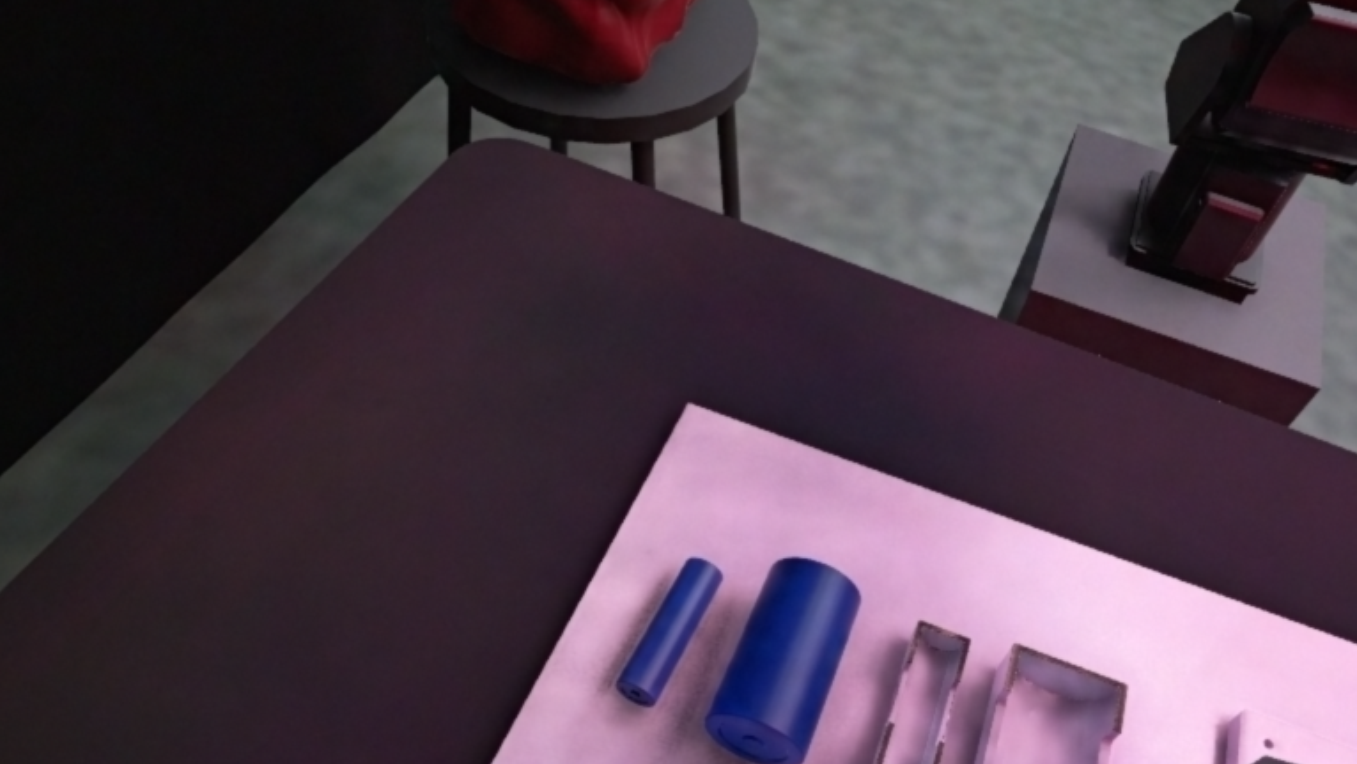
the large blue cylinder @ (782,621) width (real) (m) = 0.032
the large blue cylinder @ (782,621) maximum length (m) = 0.065
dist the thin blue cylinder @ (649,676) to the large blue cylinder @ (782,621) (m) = 0.045
